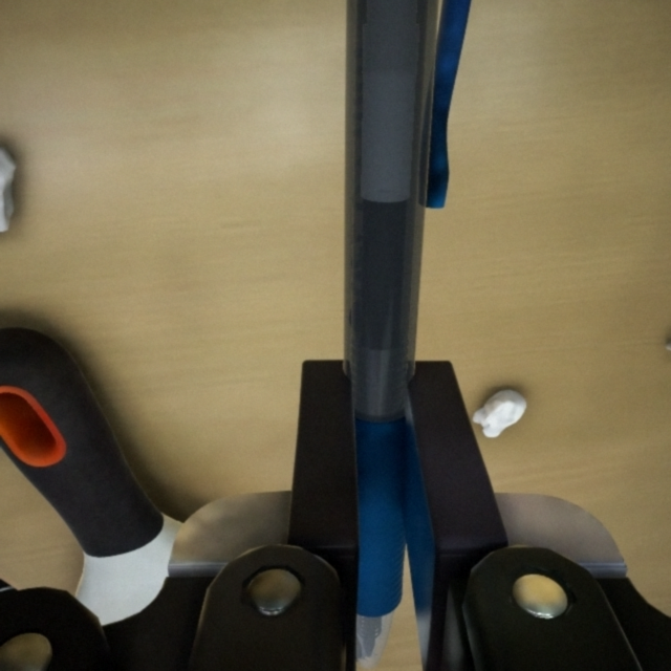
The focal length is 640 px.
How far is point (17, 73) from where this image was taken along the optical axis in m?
0.174

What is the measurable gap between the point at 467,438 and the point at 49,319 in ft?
0.628

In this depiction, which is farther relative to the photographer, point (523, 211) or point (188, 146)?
point (523, 211)

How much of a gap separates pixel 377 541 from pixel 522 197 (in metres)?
0.150

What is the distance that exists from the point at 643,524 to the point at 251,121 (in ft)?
0.989

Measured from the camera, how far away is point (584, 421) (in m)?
0.290

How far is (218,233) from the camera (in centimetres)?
21.1

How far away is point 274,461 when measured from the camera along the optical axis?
0.287m

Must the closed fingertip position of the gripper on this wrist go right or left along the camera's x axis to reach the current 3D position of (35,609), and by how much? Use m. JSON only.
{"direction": "left", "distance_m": 0.030}

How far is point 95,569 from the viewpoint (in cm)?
27.1

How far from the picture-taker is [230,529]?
0.066 meters

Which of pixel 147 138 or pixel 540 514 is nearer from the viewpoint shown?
pixel 540 514

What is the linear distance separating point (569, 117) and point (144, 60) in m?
0.127

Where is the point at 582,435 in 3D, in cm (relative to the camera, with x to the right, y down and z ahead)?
(11.4, 4.6, 29.6)

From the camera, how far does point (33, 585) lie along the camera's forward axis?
33.1 cm

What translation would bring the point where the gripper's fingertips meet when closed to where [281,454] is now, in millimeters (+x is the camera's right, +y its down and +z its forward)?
(-30, 40, 185)

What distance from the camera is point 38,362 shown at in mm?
214

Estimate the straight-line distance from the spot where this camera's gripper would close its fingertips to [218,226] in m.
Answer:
0.129

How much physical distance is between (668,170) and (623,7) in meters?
0.058

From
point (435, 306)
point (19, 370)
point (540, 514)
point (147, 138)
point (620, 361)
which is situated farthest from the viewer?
point (620, 361)

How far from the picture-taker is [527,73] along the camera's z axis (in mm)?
188

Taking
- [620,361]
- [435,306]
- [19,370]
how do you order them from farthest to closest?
[620,361], [435,306], [19,370]

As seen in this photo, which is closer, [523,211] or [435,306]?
[523,211]

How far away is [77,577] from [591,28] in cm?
33.1

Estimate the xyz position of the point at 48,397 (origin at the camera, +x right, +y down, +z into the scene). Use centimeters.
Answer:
(-9.7, 2.1, 21.7)

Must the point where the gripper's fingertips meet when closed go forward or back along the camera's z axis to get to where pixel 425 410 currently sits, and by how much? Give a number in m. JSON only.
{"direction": "back", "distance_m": 0.017}

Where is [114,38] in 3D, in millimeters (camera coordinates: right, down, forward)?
(-59, -80, 171)
